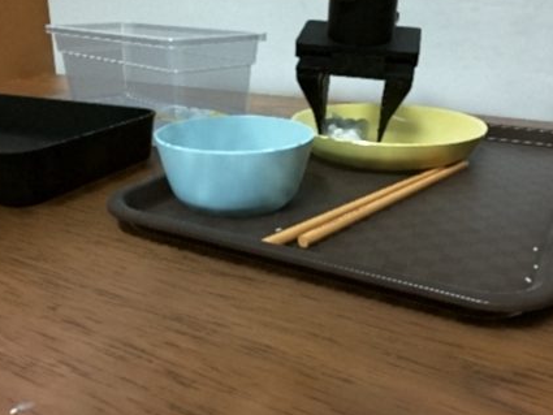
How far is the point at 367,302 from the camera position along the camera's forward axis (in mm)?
322

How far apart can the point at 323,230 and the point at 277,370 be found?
0.136 m

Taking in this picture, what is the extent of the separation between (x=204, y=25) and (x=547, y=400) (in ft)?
2.713

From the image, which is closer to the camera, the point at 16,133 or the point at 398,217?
the point at 398,217

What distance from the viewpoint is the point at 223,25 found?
3.069 ft

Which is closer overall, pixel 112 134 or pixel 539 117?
pixel 112 134

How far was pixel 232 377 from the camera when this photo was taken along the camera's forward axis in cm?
25.9

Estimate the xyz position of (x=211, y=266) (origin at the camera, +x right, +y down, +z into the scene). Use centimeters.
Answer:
(-4.0, 3.5, 36.1)

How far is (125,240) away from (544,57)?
0.580 metres

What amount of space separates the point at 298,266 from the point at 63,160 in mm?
225

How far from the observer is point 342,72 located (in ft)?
1.625

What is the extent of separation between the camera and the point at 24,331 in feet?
0.952

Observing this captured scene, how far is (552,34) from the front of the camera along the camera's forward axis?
720 millimetres

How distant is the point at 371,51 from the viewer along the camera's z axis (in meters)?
0.482

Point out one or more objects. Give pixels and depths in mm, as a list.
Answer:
- light blue bowl (264, 174): 404 mm
- black bin (78, 146): 471 mm

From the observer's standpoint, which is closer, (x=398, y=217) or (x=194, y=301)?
(x=194, y=301)

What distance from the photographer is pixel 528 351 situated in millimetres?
281

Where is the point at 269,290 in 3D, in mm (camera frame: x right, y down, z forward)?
(-4, 46, 333)
